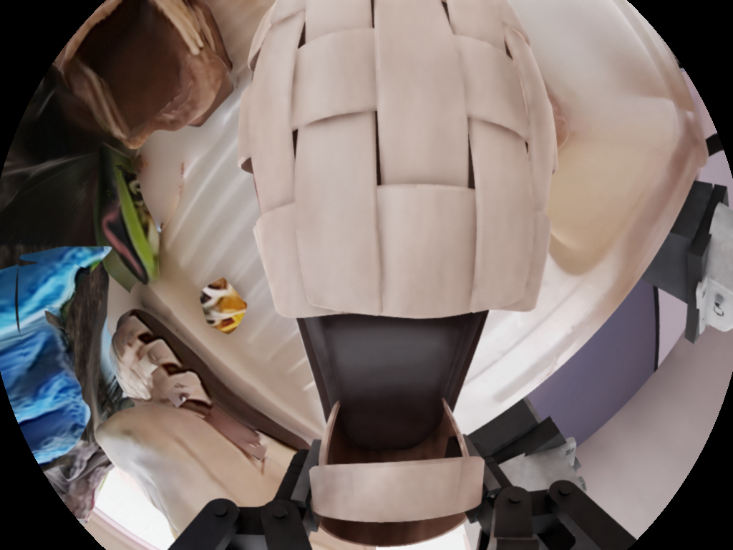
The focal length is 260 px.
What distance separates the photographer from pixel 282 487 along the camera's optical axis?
0.222ft

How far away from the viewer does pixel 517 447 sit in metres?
0.213

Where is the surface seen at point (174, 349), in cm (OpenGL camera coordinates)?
(-15.6, -6.1, -16.6)

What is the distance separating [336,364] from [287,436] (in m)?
0.162

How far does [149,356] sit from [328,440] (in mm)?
199

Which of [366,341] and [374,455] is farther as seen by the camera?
[374,455]

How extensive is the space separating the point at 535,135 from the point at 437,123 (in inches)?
0.88

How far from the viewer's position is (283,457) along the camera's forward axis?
18.0 centimetres

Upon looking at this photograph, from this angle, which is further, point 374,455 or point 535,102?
point 374,455

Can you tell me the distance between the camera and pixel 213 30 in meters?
0.093

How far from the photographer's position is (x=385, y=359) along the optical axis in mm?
100

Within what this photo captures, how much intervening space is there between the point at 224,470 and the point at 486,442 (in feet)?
0.898

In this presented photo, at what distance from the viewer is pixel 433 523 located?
76 millimetres

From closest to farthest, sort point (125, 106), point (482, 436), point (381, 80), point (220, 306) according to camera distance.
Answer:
1. point (381, 80)
2. point (125, 106)
3. point (220, 306)
4. point (482, 436)

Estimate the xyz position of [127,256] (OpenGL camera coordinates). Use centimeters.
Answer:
(-18.4, 1.4, -14.0)

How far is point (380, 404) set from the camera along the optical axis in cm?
11.0

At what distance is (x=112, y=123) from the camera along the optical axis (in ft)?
0.250
